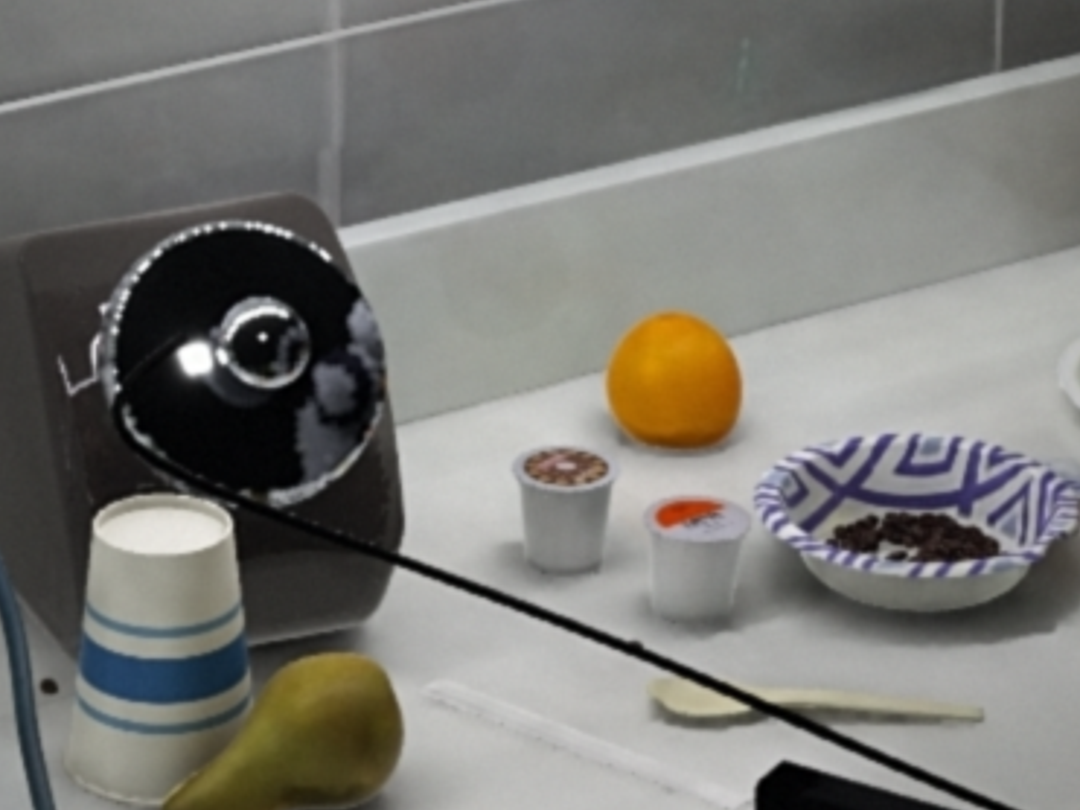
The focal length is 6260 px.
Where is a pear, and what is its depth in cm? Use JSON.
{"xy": [289, 732], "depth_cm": 265.4}
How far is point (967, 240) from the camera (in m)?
3.218
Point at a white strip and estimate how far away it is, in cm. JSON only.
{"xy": [560, 732], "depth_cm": 275.0}
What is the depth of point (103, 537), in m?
2.677
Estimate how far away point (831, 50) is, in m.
3.147
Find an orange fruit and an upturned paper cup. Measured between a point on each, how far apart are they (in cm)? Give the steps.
Orange fruit: pixel (700, 403), depth ≈ 300.7 cm
Upturned paper cup: pixel (190, 668), depth ≈ 266.8 cm
Offset across the image ≈ 24.4 cm
Depth offset = 300.7 - 266.8 = 33.9 cm
Total distance = sqrt(offset across the image^2 + depth offset^2) = sqrt(24.4^2 + 33.9^2) = 41.8 cm
